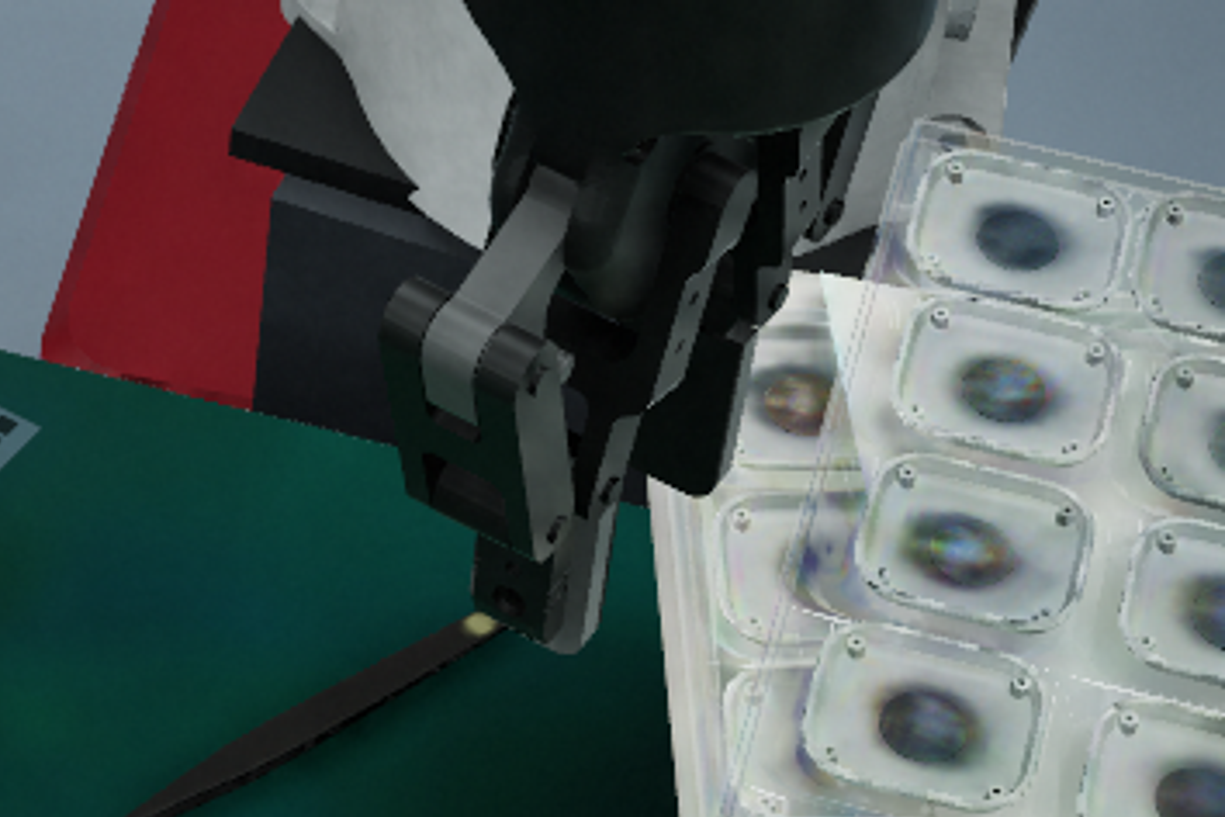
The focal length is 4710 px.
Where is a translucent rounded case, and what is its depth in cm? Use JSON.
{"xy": [901, 721], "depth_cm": 83.4}
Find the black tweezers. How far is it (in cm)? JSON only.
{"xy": [344, 697], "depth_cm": 104.1}
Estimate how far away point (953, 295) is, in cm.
89.2
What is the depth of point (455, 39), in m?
1.127
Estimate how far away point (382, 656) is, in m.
1.057
